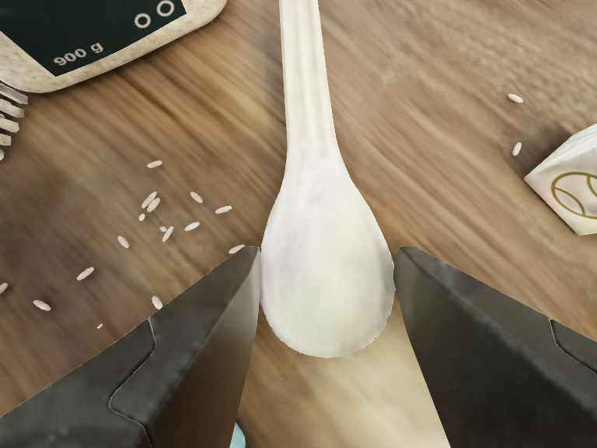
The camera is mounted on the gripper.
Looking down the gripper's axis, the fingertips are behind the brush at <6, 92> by 2 inches.
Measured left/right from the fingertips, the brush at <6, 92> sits 5 inches left.
